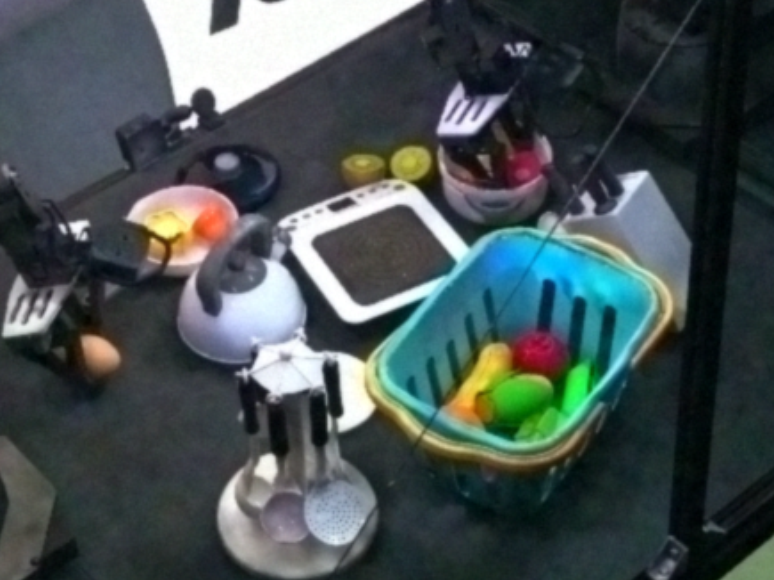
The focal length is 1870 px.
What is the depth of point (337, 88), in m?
2.113
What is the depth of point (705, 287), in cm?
134.9
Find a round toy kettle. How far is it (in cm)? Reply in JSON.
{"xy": [278, 303], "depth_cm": 177.1}
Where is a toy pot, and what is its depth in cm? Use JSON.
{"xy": [486, 210], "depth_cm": 185.8}
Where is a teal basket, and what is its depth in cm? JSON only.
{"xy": [561, 262], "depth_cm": 170.0}
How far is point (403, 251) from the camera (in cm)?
184.1
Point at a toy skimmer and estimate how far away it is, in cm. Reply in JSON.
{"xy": [317, 410], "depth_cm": 150.3}
